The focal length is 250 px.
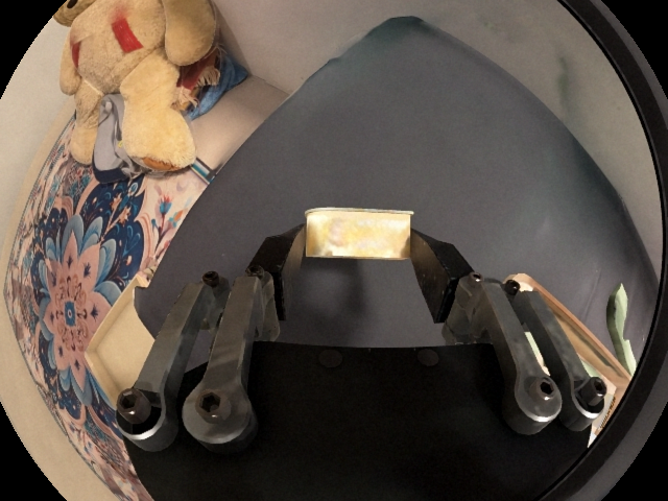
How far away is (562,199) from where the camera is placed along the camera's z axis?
220 mm

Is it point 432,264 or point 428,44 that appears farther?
point 428,44

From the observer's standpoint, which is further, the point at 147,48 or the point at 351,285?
the point at 147,48

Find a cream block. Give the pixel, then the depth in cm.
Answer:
(390, 242), 12.3 cm

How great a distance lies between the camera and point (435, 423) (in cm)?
3.3

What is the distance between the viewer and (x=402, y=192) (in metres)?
0.224

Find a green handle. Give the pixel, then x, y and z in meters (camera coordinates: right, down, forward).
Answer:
[614, 300], at (0.388, 0.069, 0.188)

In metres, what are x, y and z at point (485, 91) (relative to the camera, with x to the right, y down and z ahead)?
(0.198, -0.207, 0.241)

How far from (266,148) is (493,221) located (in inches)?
9.44

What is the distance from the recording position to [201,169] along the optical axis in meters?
0.638

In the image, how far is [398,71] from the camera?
246 mm

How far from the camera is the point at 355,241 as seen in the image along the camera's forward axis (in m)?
0.123

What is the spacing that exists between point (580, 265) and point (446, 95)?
0.270 metres

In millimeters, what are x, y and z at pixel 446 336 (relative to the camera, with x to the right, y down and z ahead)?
(39, 30, 78)

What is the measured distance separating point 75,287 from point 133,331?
1.567ft

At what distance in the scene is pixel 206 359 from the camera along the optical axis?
0.683 feet

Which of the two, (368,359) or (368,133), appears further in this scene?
(368,133)

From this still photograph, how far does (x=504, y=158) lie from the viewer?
0.228 metres

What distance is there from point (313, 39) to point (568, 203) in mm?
563
